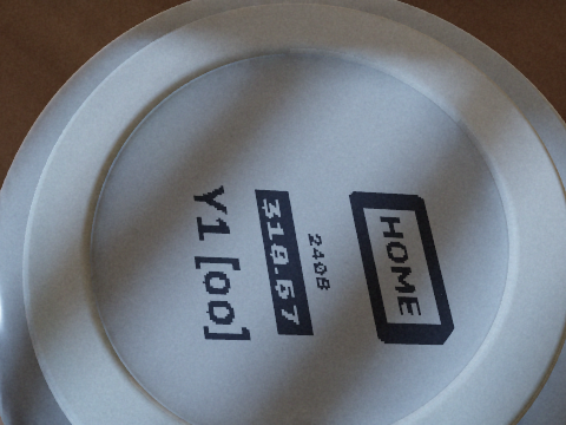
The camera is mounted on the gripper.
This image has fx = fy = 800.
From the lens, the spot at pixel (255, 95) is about 0.109m away.
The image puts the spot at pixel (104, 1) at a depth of 0.251m.
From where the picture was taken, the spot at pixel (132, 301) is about 0.098m away.
